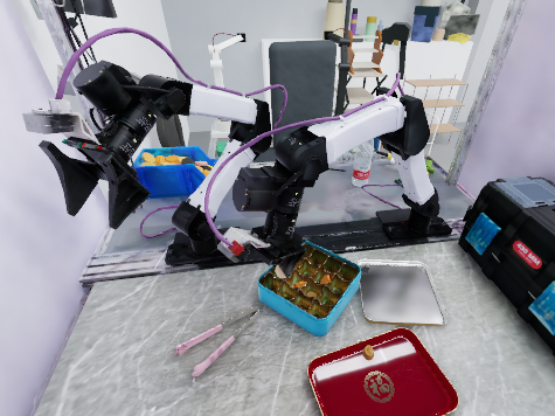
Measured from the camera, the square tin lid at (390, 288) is 70.9 cm away.
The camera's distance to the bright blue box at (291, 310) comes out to 63.0 cm.
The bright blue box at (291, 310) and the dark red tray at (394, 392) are 24.5 cm apart.
